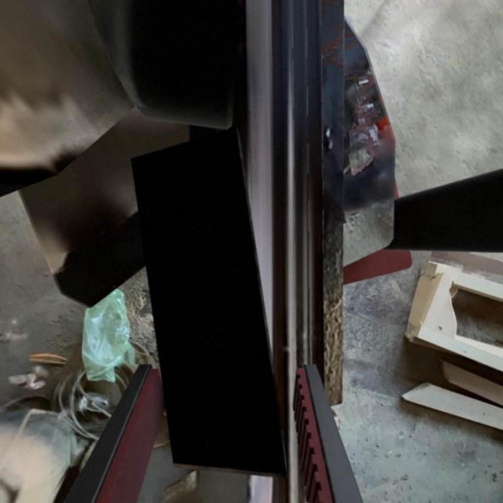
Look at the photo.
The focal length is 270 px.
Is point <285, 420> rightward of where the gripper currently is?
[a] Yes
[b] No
a
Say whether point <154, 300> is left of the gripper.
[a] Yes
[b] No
a
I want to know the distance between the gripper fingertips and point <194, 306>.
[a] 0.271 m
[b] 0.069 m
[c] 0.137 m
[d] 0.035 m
d
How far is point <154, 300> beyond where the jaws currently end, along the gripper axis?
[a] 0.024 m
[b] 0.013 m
b
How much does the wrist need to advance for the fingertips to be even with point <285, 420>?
0.005 m
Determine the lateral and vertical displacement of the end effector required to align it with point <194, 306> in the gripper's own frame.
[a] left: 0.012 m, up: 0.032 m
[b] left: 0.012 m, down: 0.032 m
a
